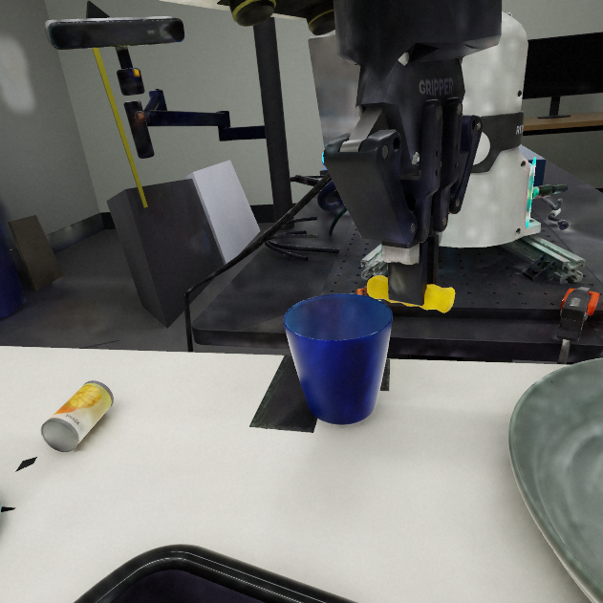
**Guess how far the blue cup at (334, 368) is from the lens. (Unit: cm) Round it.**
From the viewpoint of this photo, the blue cup at (334, 368) is 30 cm away.

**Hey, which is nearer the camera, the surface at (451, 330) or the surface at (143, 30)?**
Of the surface at (451, 330) and the surface at (143, 30), the shallower in depth is the surface at (451, 330).

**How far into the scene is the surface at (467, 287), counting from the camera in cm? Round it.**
The surface at (467, 287) appears at a camera distance of 51 cm.

